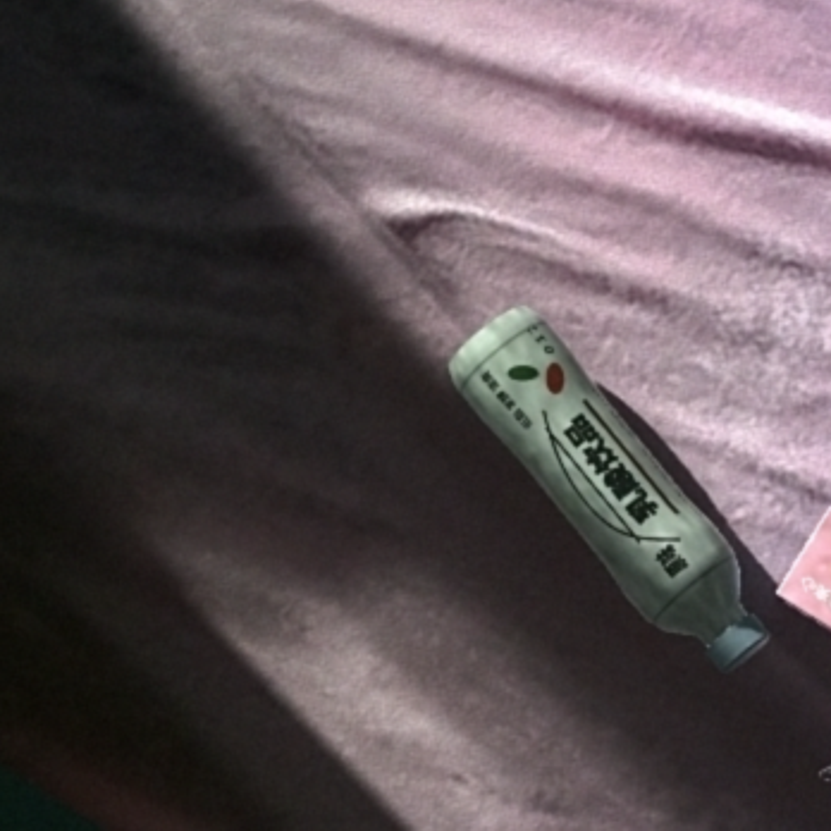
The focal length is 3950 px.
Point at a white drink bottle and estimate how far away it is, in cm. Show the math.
Pixel: (605, 483)
Opposite edges: (481, 329), (726, 630)
Apparent size = √((726 - 481)² + (630 - 329)²) = 388 px
Physical size ≈ 20.9 cm
Depth = focal length · physical size / apparent size = 3950 · 20.9 / 388 = 212.8 cm
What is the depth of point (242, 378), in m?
2.19
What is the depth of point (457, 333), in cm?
219.1
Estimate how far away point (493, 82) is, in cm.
221.1
